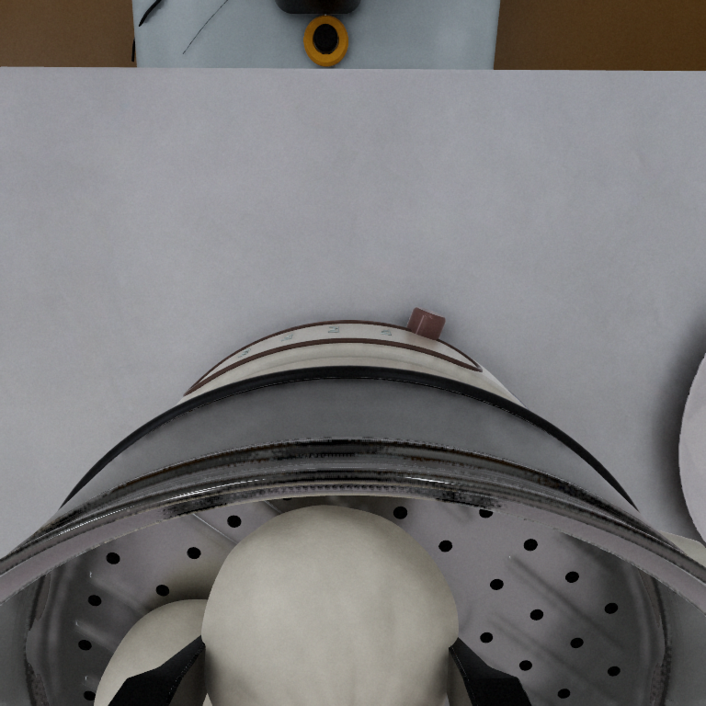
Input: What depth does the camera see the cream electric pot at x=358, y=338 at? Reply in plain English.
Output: Its depth is about 239 mm.
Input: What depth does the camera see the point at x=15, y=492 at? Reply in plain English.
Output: Its depth is about 350 mm.
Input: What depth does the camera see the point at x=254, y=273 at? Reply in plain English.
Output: Its depth is about 310 mm.
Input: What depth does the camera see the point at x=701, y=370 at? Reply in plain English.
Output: Its depth is about 306 mm.
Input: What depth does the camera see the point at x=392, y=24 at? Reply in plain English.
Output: Its depth is about 700 mm.
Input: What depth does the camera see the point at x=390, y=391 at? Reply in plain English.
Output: Its depth is about 159 mm.
